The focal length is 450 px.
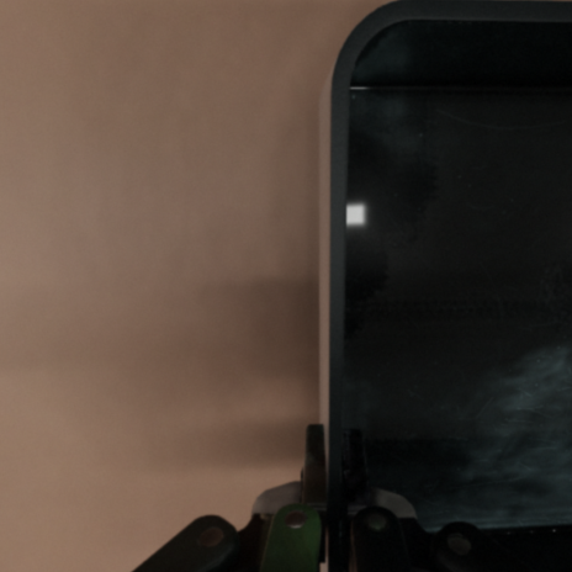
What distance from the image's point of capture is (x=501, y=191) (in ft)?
0.575

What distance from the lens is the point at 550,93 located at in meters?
0.164

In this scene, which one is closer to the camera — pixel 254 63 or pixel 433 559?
pixel 433 559

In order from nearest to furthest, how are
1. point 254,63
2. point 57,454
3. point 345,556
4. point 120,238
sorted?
point 345,556 < point 254,63 < point 120,238 < point 57,454

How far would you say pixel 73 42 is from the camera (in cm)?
16.6

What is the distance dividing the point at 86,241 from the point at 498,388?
19.2 cm

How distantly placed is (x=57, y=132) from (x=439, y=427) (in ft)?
0.668

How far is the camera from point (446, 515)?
0.759 ft

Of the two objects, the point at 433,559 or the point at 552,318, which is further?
the point at 552,318

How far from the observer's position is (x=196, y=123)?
0.569ft

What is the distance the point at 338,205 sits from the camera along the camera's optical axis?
0.281 feet

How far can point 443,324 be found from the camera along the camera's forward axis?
19.4cm

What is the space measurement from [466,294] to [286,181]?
0.089 m

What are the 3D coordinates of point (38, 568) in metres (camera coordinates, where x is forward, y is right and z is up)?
(0.250, -0.137, -0.158)

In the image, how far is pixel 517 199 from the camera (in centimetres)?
17.6

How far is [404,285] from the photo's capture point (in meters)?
0.189

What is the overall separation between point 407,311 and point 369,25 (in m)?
0.134

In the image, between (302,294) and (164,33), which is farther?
(302,294)

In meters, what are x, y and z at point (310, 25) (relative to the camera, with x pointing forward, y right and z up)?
(0.162, 0.009, 0.088)

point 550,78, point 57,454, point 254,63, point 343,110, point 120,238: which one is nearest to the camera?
point 343,110

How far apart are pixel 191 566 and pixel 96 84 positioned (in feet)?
0.513

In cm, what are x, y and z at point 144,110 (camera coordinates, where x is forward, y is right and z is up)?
(17.2, -4.9, 6.2)

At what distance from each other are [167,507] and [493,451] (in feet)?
0.570
